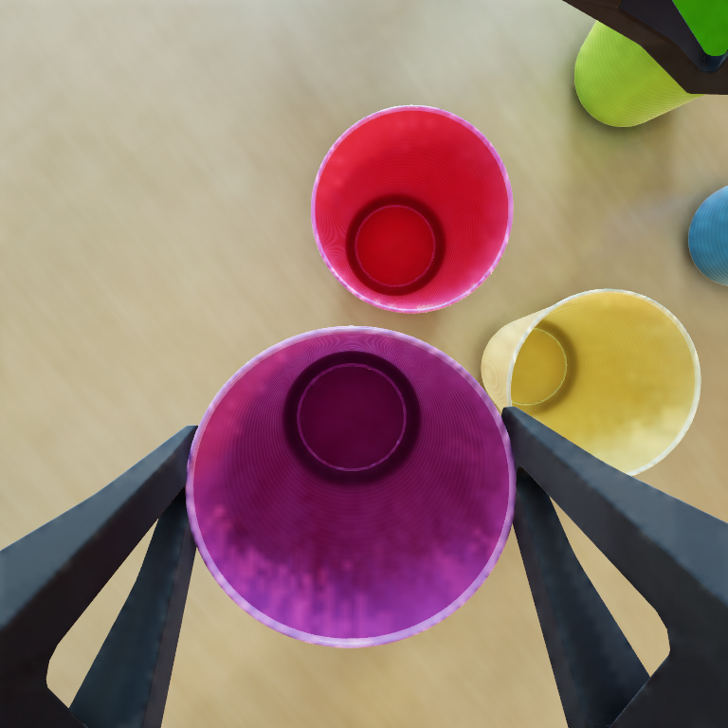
The reddish-pink plastic cup near x=406, y=186 sits 23.7 centimeters from the camera.
Taking depth into account, the purple plastic cup near x=395, y=476 and the reddish-pink plastic cup near x=406, y=186 are 14.7 centimeters apart.
The purple plastic cup near x=395, y=476 appears at a camera distance of 18.1 centimeters.
The distance from the camera to the surface at x=181, y=613 comes out to 10.1 centimeters.
Comparing the surface at x=181, y=440 and the surface at x=228, y=354, the smaller distance from the camera belongs to the surface at x=181, y=440.
